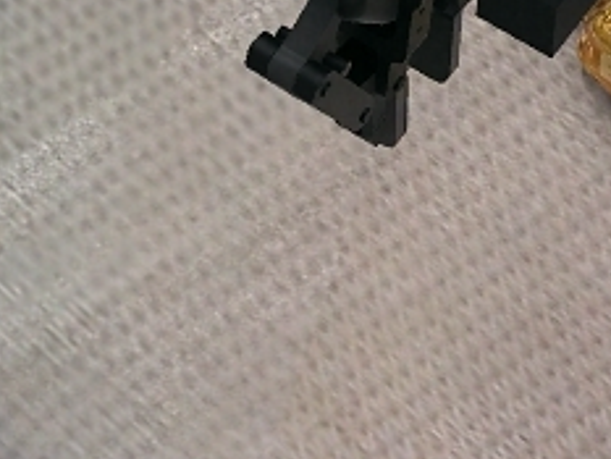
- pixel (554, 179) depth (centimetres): 161
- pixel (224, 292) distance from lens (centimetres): 159
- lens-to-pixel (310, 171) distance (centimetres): 161
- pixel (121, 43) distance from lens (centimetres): 164
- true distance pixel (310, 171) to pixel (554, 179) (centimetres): 9
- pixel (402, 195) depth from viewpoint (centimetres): 161
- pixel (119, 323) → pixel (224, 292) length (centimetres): 4
